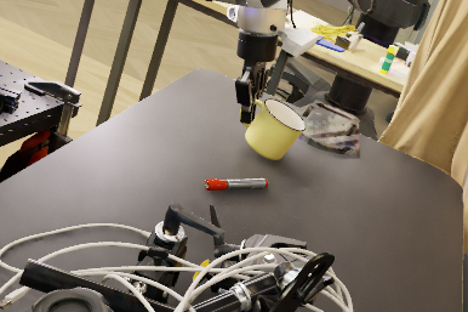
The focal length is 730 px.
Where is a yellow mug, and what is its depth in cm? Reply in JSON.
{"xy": [266, 126], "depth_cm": 138.1}
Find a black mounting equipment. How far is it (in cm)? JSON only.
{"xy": [165, 234], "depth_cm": 85.4}
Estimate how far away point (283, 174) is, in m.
1.387
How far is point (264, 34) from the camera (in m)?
1.342
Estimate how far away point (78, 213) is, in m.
1.024
